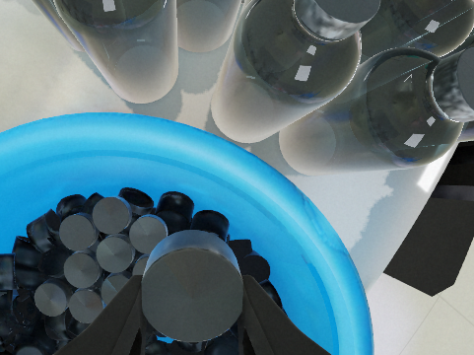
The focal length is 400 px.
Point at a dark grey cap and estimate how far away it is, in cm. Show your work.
Position in the image: (189, 306)
Edge pixels: (192, 230), (192, 342)
Span in pixels = 342 - 230 = 112 px
Real span ≈ 3.1 cm
Distance from the camera = focal length · real span / span in pixels = 400 · 3.1 / 112 = 11.1 cm
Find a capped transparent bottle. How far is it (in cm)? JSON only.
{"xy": [113, 31], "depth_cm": 17.1}
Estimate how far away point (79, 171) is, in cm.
25.9
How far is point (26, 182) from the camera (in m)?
0.246
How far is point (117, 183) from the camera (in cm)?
31.9
